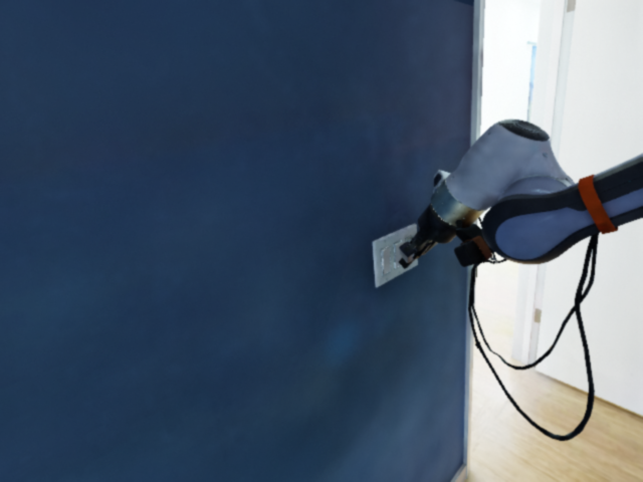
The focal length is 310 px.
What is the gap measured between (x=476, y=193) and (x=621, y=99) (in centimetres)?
127.2

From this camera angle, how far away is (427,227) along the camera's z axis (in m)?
0.583

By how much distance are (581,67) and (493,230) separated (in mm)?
1391

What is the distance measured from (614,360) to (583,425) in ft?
5.576

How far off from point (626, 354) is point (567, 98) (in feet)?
3.949

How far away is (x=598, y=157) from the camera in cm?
132.5

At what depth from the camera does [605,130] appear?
1283 millimetres

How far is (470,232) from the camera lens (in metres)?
0.543

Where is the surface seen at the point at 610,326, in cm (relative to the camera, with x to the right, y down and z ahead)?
(135.9, 40.4, 146.9)

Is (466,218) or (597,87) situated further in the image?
(597,87)

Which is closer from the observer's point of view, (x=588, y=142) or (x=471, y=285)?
(x=471, y=285)

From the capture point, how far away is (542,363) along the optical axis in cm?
176.8

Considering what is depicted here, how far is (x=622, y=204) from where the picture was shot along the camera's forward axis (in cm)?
33.8

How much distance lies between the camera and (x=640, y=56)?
115.2 cm

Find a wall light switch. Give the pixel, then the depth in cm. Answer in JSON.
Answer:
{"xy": [383, 278], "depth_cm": 73.2}

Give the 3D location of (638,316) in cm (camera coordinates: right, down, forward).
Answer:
(139.9, 33.5, 137.9)

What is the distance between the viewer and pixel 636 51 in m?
1.156
